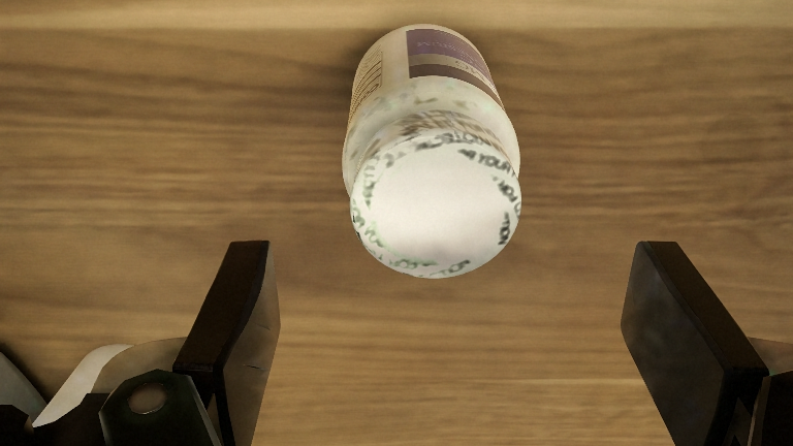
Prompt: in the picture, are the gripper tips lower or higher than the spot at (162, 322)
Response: The gripper tips are higher in the picture.

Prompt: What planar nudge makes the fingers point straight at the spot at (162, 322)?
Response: 10.7 cm left and 9.8 cm down, roughly.

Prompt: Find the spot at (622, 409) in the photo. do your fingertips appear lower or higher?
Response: The fingertips are higher in the photo.

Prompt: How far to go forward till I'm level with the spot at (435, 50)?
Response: 7.2 cm.

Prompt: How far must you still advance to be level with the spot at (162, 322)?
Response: Close to 10.5 cm.

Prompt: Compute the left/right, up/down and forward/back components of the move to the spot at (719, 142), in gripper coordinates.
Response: Shift 10.4 cm right, 1.9 cm down and 10.6 cm forward.

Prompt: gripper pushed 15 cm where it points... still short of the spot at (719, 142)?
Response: no

